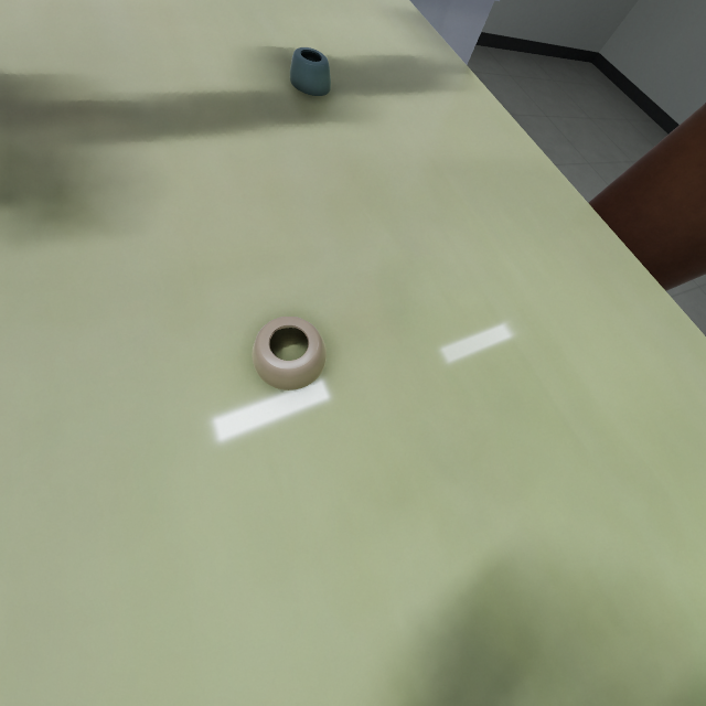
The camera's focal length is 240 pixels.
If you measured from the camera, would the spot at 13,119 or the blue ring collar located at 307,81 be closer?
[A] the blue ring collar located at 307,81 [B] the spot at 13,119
[B]

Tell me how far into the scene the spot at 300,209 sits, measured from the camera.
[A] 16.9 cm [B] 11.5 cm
[A]

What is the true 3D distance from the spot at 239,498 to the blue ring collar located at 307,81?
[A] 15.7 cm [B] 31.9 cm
[B]

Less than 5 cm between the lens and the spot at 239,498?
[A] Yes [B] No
[B]

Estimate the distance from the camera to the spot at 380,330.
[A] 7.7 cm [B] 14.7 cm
[B]

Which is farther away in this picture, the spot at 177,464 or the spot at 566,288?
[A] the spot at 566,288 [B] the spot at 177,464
[A]

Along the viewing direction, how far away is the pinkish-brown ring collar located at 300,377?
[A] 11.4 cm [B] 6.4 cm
[A]

